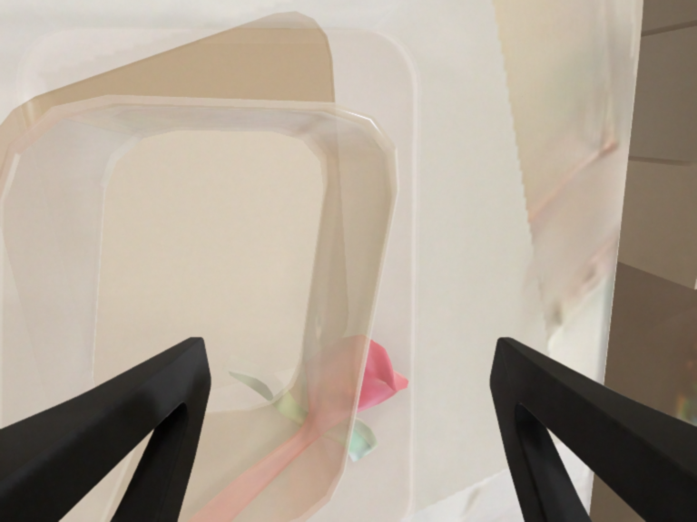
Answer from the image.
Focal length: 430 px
Q: What's the distance from my viewpoint to the spot at pixel 189,473 (cm)?
A: about 8.9 cm
Q: Compute the depth of the spot at pixel 510,370 in camera coordinates. (in cm)
A: about 8.9 cm
Q: What is the direct line distance between the spot at pixel 583,395 and the spot at pixel 568,483 (cm)?
A: about 2.6 cm
Q: Distance to the spot at pixel 515,362 exceeds distance to the spot at pixel 583,395 by how much (cm)?
A: about 2.2 cm
